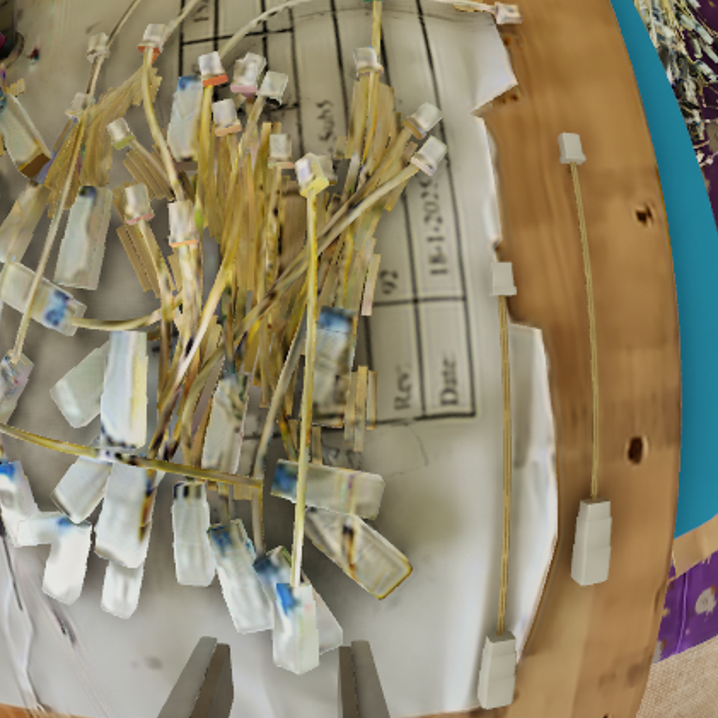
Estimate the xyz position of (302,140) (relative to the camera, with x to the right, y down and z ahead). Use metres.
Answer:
(-0.017, -0.067, 0.145)

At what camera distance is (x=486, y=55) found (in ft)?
0.482

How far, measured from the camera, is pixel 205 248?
0.143 metres

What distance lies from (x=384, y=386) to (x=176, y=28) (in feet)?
0.466

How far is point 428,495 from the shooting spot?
14.8 cm

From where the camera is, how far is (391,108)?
0.474 ft

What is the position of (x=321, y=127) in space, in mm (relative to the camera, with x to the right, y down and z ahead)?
(-11, -72, 146)

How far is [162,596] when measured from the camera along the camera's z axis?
0.142 metres

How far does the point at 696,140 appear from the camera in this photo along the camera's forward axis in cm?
47.7

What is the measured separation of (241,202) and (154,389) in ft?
0.200

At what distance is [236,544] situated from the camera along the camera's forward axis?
13.4 cm

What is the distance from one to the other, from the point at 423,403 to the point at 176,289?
81mm

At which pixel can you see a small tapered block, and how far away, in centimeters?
(597, 550), 14.4 centimeters

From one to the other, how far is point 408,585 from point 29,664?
0.148m

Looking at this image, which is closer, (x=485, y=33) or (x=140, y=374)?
(x=140, y=374)

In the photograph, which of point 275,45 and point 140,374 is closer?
point 140,374

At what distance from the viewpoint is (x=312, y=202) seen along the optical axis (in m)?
0.132
